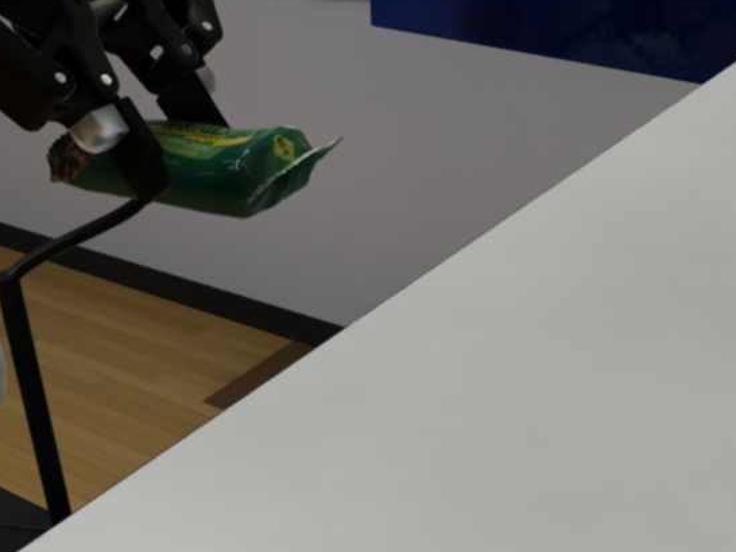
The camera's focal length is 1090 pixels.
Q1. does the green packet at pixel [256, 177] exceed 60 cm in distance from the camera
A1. no

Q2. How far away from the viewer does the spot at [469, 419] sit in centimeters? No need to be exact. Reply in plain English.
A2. The depth is 30 cm.

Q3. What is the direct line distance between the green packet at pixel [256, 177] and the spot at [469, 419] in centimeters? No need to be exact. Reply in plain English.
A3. Around 14 cm.

